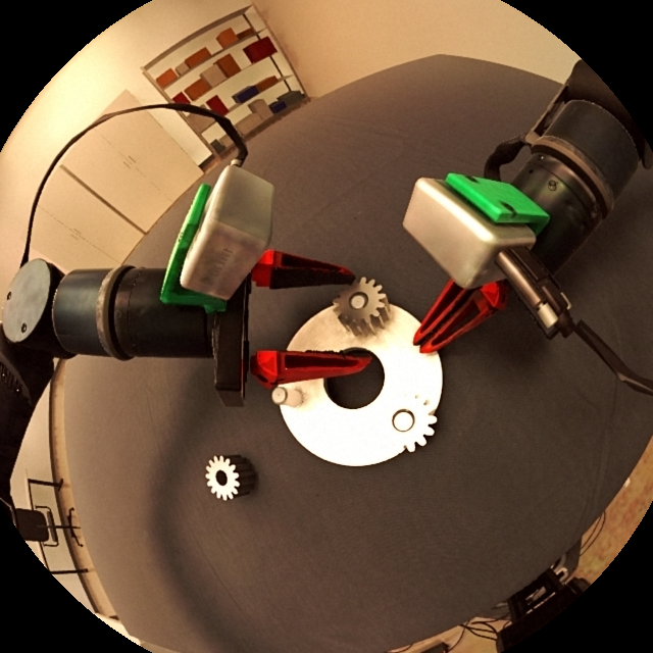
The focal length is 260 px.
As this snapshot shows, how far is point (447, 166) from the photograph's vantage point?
0.831ft

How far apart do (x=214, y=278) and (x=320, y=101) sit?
698 millimetres

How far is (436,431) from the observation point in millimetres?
166

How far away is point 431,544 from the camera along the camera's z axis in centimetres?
13.1

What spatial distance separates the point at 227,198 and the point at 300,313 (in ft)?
0.581

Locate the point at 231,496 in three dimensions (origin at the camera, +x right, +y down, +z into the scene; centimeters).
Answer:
(-8.2, 14.6, 17.5)

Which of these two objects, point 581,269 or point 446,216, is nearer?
point 446,216

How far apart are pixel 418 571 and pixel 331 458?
125 millimetres

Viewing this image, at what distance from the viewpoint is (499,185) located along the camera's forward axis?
0.082 meters

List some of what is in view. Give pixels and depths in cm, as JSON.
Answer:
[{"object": "silver gear", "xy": [358, 318], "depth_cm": 18.6}]

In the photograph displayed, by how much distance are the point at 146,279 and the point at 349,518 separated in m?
0.219

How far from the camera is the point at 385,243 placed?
0.243 metres

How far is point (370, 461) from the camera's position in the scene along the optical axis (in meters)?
0.167

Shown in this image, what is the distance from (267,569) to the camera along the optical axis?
15.9cm

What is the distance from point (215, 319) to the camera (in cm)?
12.1

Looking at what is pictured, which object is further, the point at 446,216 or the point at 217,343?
the point at 217,343

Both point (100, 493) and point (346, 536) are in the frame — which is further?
point (100, 493)

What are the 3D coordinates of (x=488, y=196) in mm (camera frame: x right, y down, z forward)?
(56, -45, 68)
